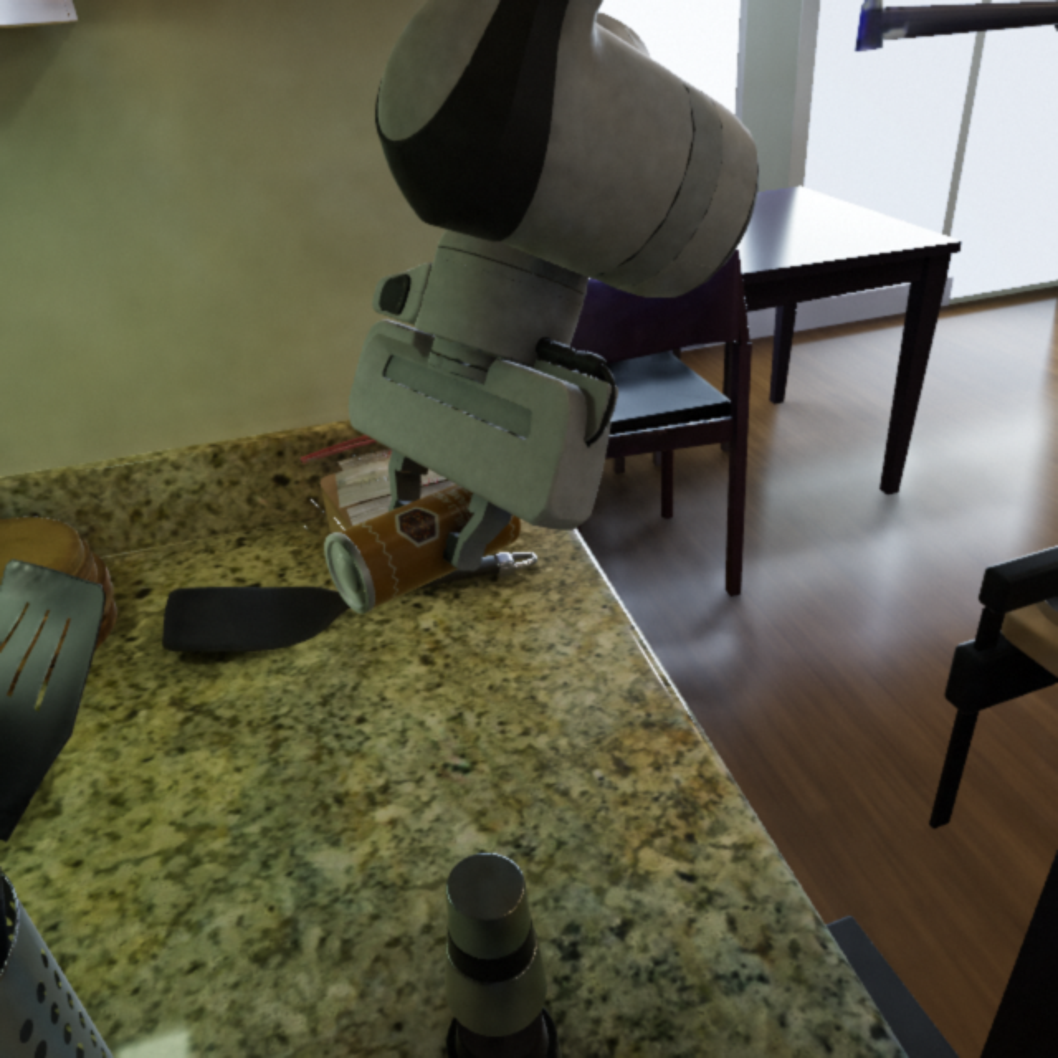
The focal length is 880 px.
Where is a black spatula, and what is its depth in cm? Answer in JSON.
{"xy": [222, 625], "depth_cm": 77.0}
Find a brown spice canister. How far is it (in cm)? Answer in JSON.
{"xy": [394, 566], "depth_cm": 48.8}
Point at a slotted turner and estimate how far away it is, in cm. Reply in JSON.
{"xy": [19, 766], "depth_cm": 35.2}
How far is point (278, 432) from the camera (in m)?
0.906
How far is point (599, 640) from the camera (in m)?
0.739
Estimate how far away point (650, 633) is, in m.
2.166
